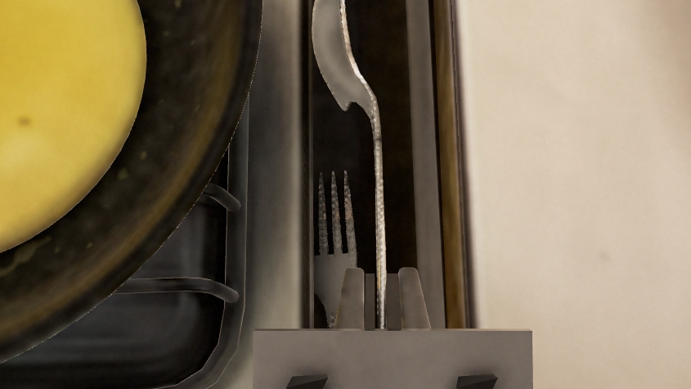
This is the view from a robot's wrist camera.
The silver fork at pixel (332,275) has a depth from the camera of 449 mm.
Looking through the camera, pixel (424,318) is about 175 mm away.
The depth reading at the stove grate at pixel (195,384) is 313 mm.
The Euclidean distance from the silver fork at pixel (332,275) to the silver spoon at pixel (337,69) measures 180 mm.
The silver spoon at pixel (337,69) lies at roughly 288 mm from the camera.
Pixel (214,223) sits 345 mm from the camera.
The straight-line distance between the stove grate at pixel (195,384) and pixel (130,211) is 66 mm.
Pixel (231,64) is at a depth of 273 mm.
